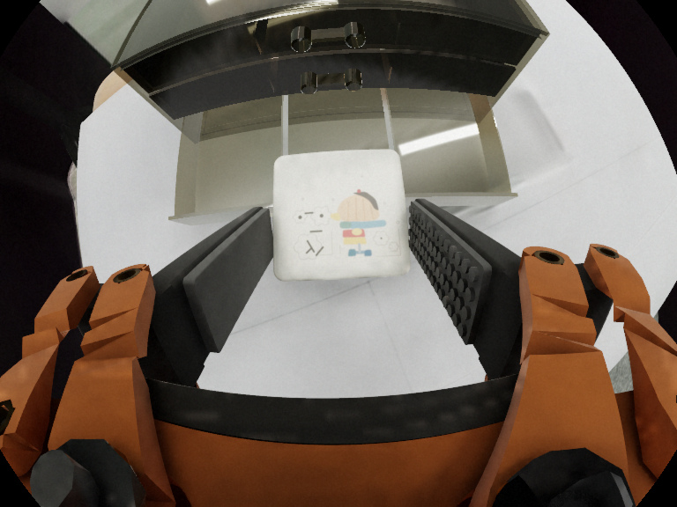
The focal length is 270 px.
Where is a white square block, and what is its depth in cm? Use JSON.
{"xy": [331, 238], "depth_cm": 10.9}
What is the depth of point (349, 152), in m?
0.113
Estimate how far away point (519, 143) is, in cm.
17.5
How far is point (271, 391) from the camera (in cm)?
16.6
